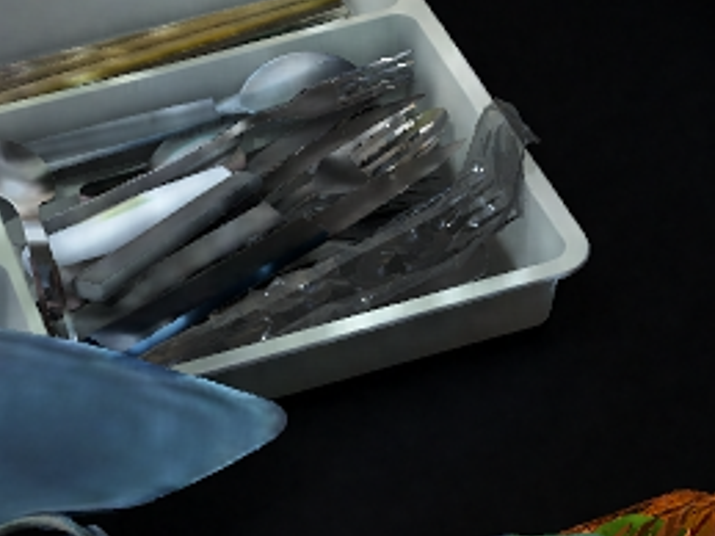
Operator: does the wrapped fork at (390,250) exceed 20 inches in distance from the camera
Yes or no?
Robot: yes
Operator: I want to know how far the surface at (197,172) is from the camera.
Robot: The depth is 39.3 inches.
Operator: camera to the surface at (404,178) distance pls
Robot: Approximately 38.3 inches.
